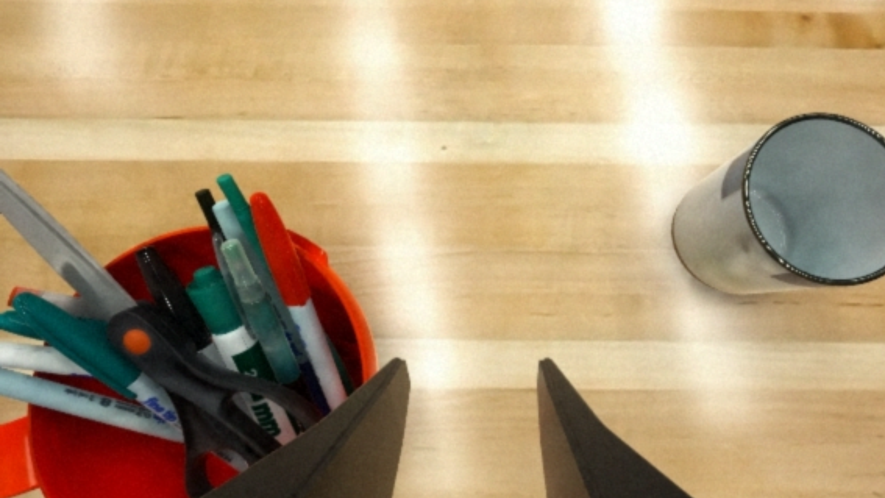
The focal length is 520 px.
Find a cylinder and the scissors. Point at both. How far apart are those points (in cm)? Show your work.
Cylinder: pixel (806, 225), depth ≈ 28.4 cm
Scissors: pixel (150, 328), depth ≈ 20.8 cm
Difference in the image plane ≈ 31.0 cm
Depth difference = 28.4 - 20.8 = 7.6 cm
Total distance = √(difference in the image plane² + depth difference²) = √(31.0² + 7.6²) = 31.9 cm
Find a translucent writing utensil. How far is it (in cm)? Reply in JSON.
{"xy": [280, 361], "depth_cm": 23.4}
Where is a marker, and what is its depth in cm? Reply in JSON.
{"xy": [323, 370], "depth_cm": 24.5}
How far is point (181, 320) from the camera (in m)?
0.222
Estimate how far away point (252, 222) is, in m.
0.209
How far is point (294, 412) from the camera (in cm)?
21.5
